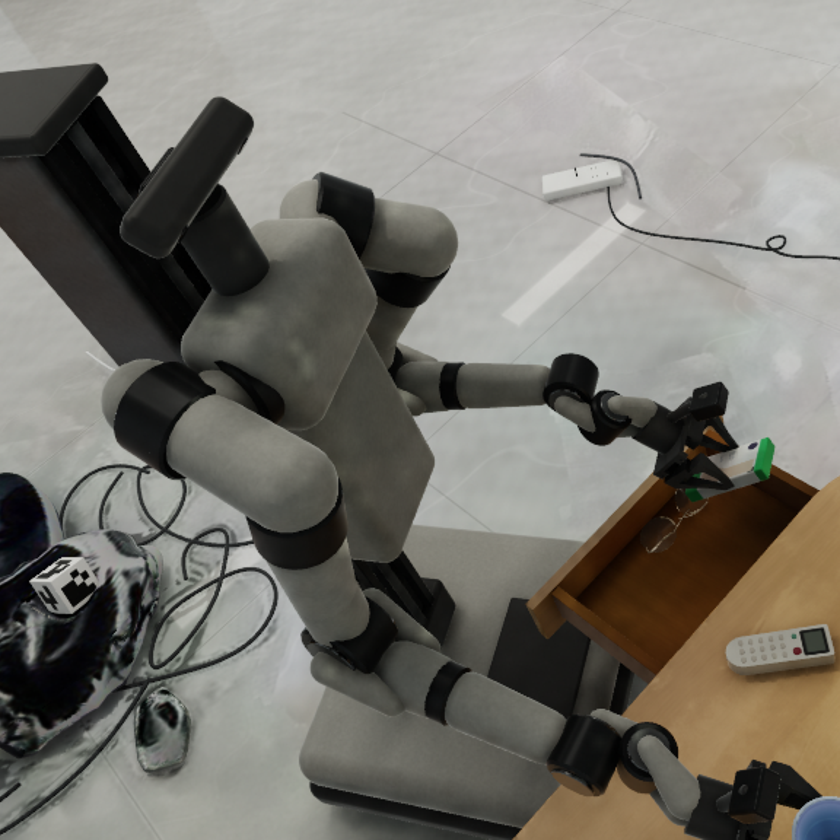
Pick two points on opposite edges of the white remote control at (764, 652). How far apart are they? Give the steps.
Physical span ≈ 12.3 cm
Endpoints: (726, 658), (832, 643)
Span in the image = √((832 − 726)² + (658 − 643)²) = 107 px
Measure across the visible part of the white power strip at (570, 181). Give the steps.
Physical span ≈ 20.9 cm
Endpoints: (542, 188), (621, 171)
Span in the image = √((621 − 542)² + (188 − 171)²) = 81 px
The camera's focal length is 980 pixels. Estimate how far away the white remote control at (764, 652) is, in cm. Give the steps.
Distance from the camera = focal length × physical span / span in the image = 980 × 12.3 / 107 = 112.7 cm
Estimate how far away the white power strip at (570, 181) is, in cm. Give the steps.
Distance from the camera = focal length × physical span / span in the image = 980 × 20.9 / 81 = 252.9 cm
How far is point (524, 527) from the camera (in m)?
1.94
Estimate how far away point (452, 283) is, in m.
2.46
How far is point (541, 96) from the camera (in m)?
2.90
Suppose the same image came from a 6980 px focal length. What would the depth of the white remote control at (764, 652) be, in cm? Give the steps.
Distance from the camera = focal length × physical span / span in the image = 6980 × 12.3 / 107 = 802.4 cm
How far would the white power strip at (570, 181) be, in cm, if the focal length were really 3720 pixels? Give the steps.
Distance from the camera = focal length × physical span / span in the image = 3720 × 20.9 / 81 = 959.9 cm
